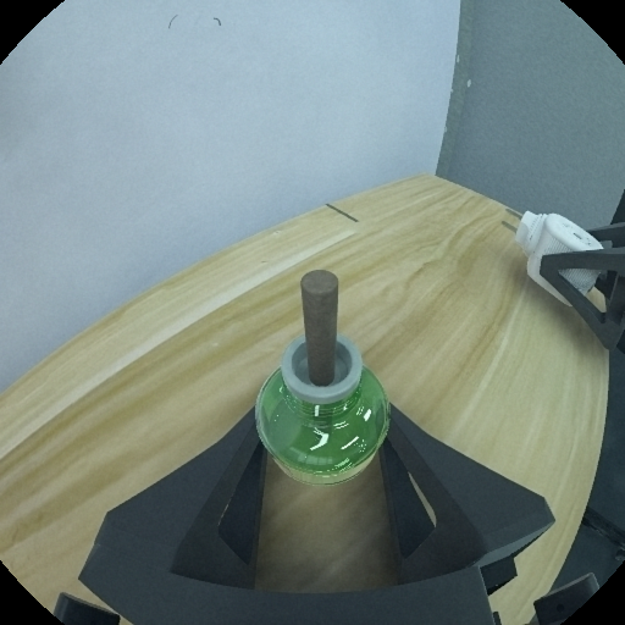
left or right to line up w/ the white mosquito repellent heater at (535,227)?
right
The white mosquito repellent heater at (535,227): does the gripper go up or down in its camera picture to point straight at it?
up
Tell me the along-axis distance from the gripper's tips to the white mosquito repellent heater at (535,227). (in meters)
0.082
